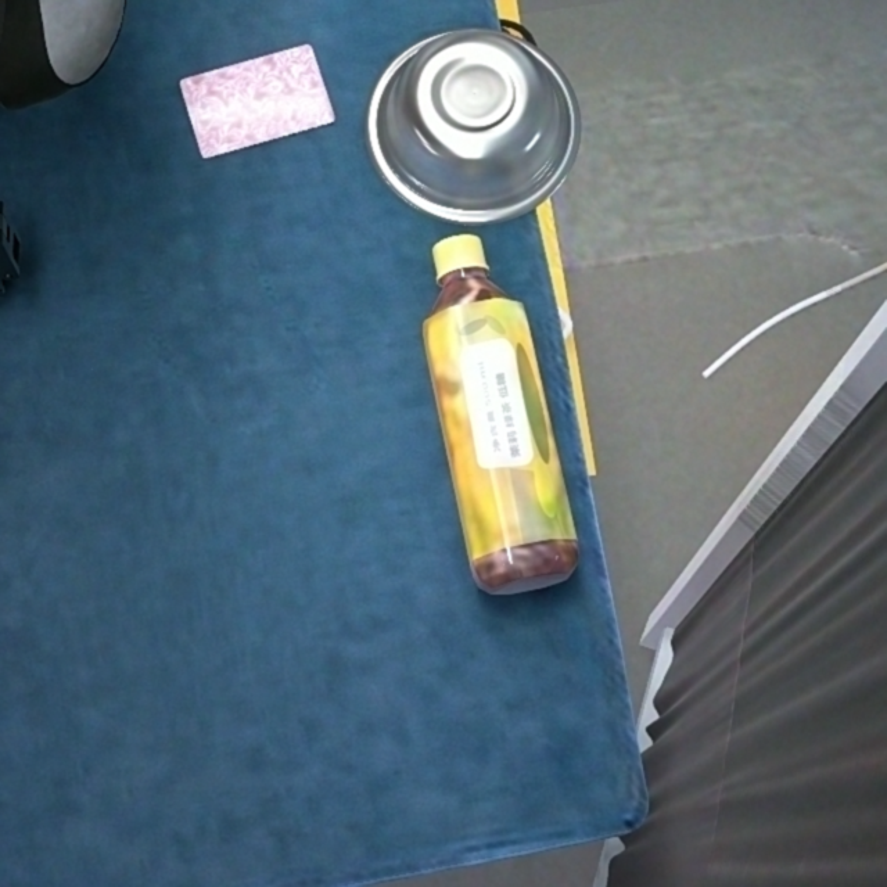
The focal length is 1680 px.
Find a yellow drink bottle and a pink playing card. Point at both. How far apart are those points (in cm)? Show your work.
Yellow drink bottle: pixel (495, 433), depth ≈ 94.0 cm
Pink playing card: pixel (239, 104), depth ≈ 105.8 cm
Gap across the image ≈ 26.0 cm
Depth gap = 105.8 − 94.0 = 11.8 cm
Total distance = √(gap across the image² + depth gap²) = √(26.0² + 11.8²) = 28.6 cm
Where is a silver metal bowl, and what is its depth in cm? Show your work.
Position in the image: (498, 153)
Edge pixels: (364, 126), (580, 126)
Size in the image = 580 − 364 = 216 px
Real size ≈ 13.5 cm
Depth = focal length × real size ÷ size in the image = 1680 × 13.5 ÷ 216 = 105.0 cm
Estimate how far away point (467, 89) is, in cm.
101.8
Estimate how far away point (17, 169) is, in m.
1.046
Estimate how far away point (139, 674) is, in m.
0.962
